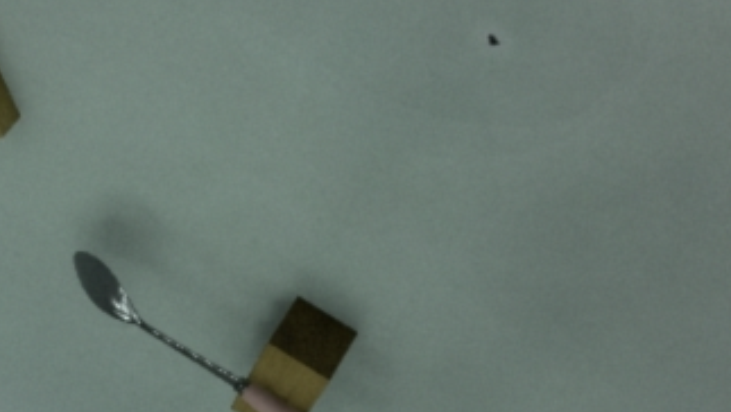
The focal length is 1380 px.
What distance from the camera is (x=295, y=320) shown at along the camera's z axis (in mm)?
553

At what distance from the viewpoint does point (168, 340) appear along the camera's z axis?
0.561m

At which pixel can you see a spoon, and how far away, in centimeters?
(118, 302), 55.6 centimeters

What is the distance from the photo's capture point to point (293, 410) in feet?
1.843

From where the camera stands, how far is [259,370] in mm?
558
